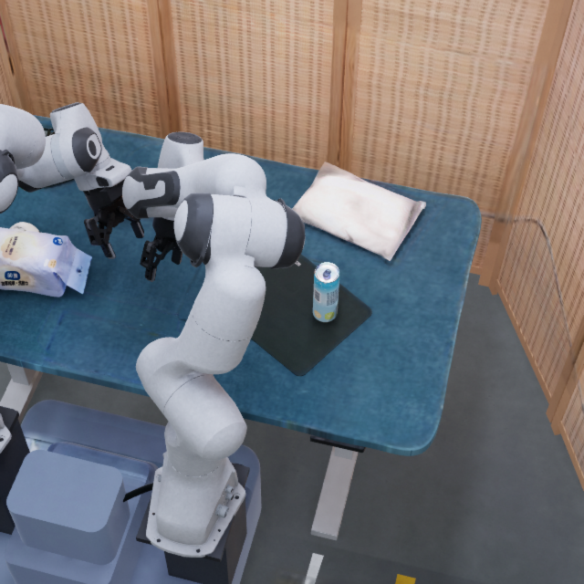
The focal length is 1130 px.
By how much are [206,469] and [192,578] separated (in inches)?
18.98

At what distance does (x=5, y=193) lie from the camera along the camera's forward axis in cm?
188.6

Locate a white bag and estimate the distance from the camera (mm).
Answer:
(341,212), 2630 mm

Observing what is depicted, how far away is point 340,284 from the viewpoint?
255.9cm

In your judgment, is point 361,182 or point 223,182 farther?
point 361,182

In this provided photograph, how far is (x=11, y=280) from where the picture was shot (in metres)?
2.498

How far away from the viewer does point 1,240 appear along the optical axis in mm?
2487

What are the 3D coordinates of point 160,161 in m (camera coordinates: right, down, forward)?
(-0.264, -0.261, 2.256)

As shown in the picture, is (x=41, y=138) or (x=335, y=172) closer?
(x=41, y=138)

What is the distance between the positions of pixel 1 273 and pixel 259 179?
0.844 meters

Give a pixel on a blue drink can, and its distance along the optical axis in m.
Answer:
[329,292], 2.403 m

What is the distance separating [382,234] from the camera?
260.6cm

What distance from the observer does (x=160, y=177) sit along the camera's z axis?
2040 mm

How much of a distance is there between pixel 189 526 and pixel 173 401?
1.052 ft

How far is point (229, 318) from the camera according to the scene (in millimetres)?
1801

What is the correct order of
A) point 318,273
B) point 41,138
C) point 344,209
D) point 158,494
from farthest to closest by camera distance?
1. point 344,209
2. point 318,273
3. point 158,494
4. point 41,138

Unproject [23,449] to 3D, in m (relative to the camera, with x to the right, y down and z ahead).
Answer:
(-0.588, 0.344, 2.461)

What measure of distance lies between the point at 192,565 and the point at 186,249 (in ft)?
2.911

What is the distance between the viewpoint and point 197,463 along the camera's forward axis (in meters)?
2.059
